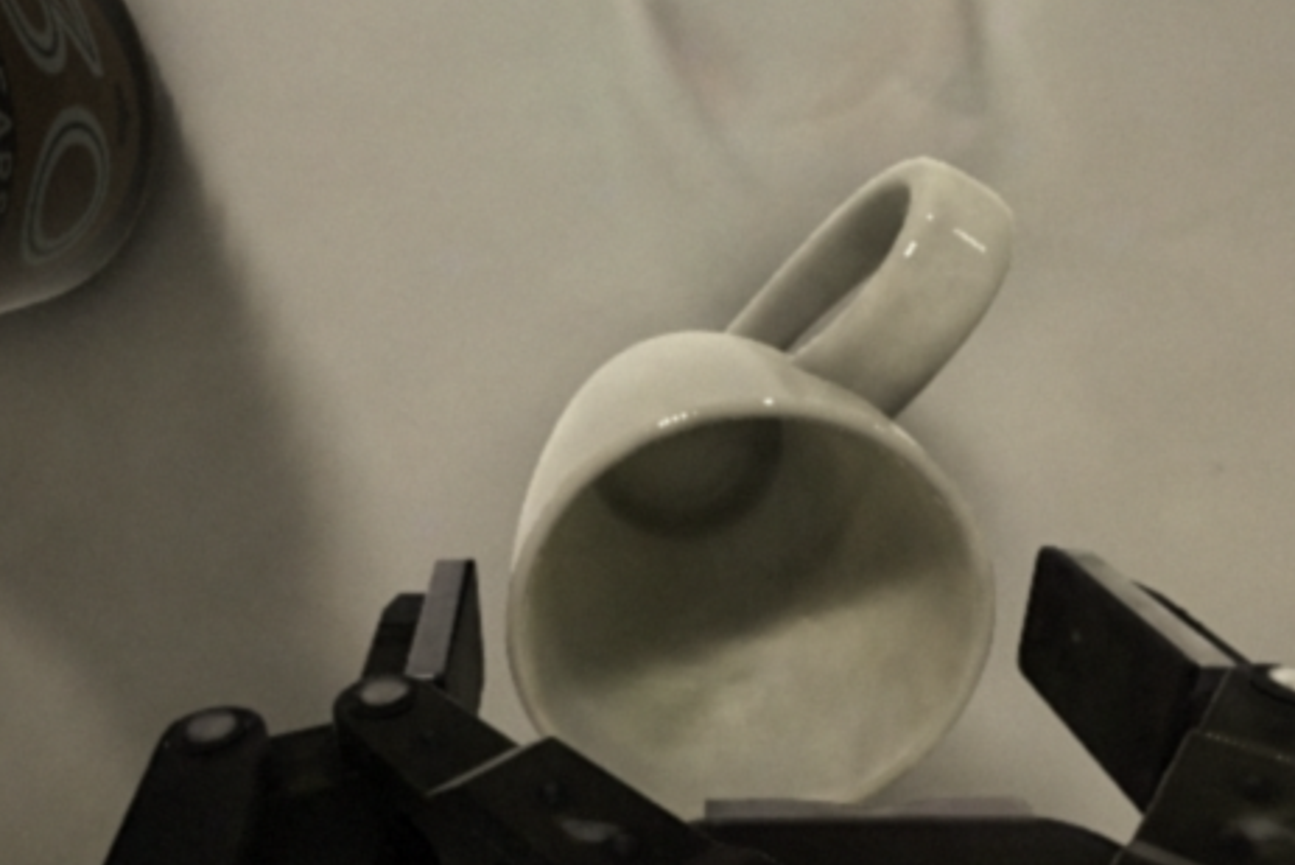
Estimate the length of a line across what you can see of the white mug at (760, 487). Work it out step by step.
Actual size ~ 6.0 cm
Edge pixels: (534, 475), (964, 498)
Apparent size = sqrt((964 - 534)**2 + (498 - 475)**2) = 431 px
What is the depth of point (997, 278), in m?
0.136
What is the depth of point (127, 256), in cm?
22.5
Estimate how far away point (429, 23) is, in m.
0.204
